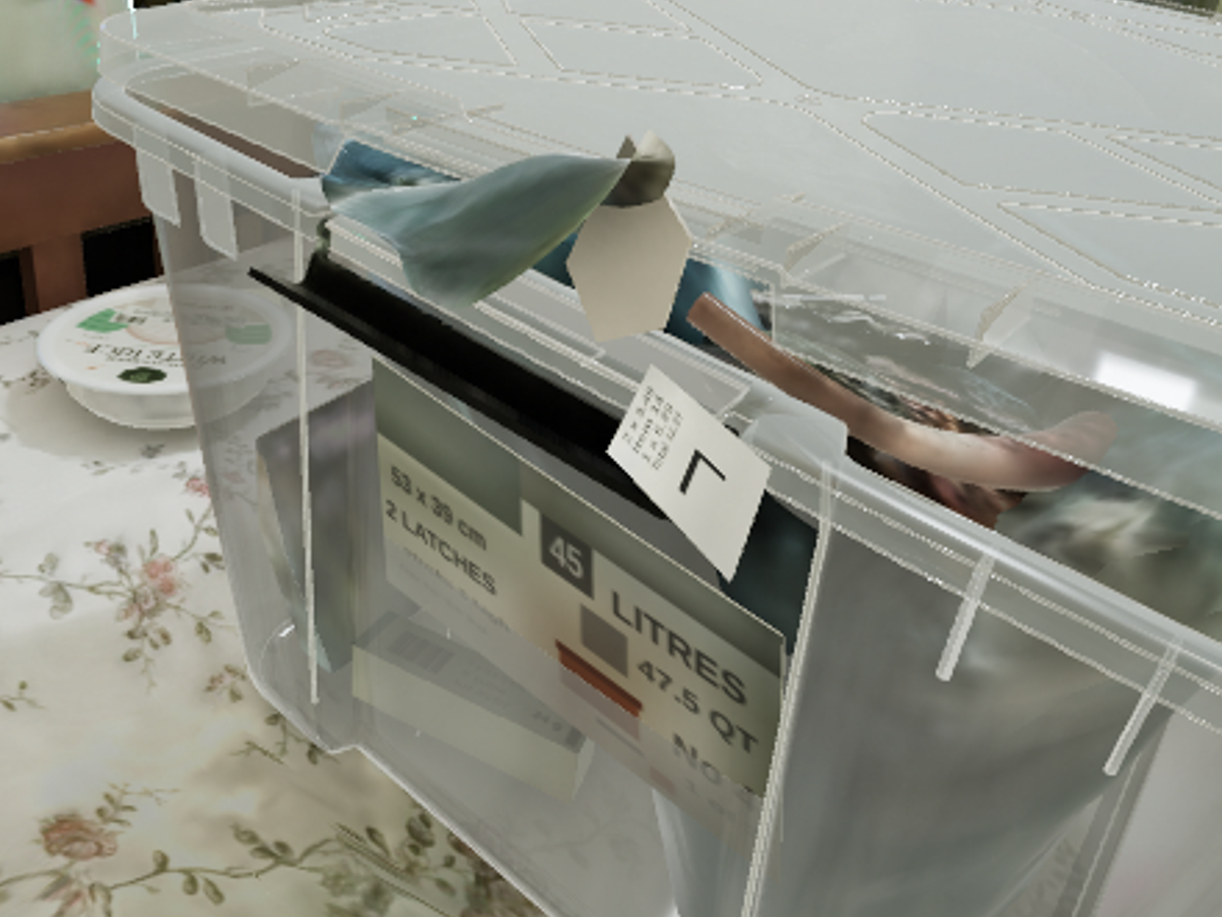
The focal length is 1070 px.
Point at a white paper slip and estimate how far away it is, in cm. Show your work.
Location: (717, 462)
Edge pixels: (630, 404), (751, 524)
Apparent size = sqrt((751 - 630)^2 + (524 - 404)^2) = 170 px
Real size ≈ 3.2 cm
Depth = focal length * real size / apparent size = 1070 * 3.2 / 170 = 20.1 cm
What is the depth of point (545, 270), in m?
0.26
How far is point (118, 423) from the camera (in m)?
0.58
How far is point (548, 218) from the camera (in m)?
0.16
